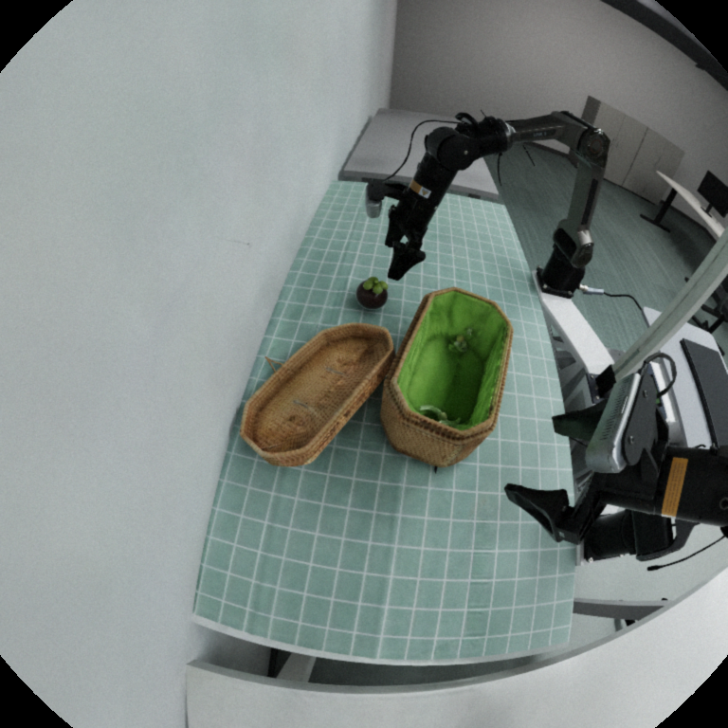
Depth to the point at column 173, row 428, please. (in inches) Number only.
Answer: 12.6
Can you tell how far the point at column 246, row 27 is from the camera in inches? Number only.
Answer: 9.4
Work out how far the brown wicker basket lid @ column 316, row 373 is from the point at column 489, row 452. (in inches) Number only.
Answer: 12.5
